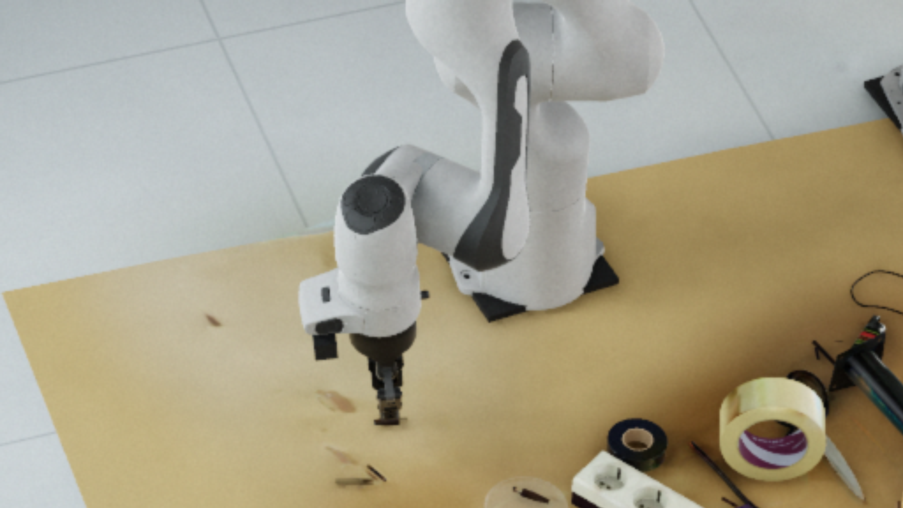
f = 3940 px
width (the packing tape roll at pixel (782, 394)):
0.1 m
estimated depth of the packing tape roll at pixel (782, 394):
4.4 m
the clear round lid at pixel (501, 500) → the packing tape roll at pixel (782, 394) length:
0.3 m
